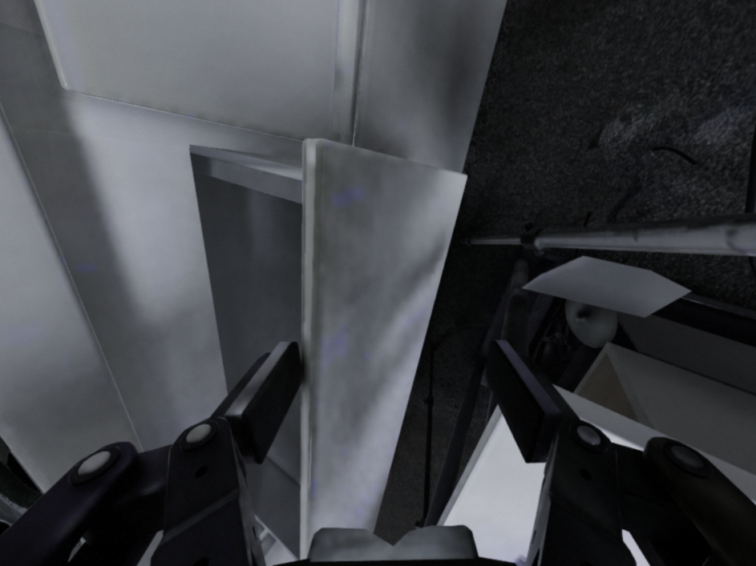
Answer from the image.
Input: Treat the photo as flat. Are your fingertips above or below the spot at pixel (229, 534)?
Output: In the photo, the fingertips are above the spot at pixel (229, 534).
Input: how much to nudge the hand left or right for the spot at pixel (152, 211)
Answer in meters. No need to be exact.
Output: I'd say 0.15 m left.
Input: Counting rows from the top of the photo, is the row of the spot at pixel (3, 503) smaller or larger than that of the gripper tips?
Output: The row number is larger for the spot at pixel (3, 503).
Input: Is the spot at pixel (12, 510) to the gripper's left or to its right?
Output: Easy: left.
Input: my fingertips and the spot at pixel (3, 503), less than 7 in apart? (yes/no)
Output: no
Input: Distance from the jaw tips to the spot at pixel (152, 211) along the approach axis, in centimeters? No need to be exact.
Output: Estimated 5 cm.
